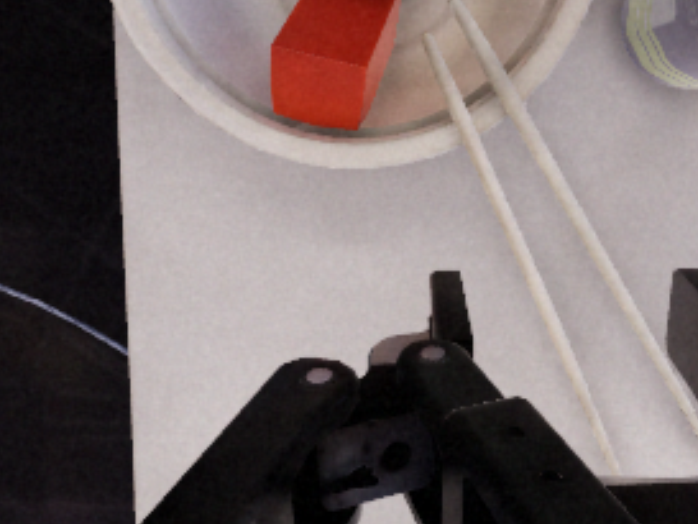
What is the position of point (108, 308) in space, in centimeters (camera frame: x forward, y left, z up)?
(113.8, 35.4, -6.3)

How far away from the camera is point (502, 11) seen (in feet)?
0.80

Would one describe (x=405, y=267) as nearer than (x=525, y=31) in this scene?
No

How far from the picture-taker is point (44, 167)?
3.609 feet

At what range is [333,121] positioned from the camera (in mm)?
224

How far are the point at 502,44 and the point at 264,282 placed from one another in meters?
0.14

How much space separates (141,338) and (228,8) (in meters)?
0.14

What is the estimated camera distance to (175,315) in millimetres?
307

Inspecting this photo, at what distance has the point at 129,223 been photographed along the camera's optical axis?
0.986 ft

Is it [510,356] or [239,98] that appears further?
[510,356]

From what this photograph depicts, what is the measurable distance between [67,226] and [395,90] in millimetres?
958

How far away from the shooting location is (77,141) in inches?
42.67

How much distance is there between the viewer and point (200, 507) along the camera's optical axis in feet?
0.29

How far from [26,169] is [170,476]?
2.965 ft

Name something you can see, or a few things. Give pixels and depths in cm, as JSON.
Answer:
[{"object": "red block", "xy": [308, 70], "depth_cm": 21.0}, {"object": "chopsticks", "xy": [535, 285], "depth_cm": 23.7}, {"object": "chopstick", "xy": [461, 11], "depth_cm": 19.3}]

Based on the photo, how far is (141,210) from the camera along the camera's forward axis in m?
0.30

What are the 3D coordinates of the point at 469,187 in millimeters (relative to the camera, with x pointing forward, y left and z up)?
(278, -48, 30)

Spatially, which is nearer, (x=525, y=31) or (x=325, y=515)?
(x=325, y=515)
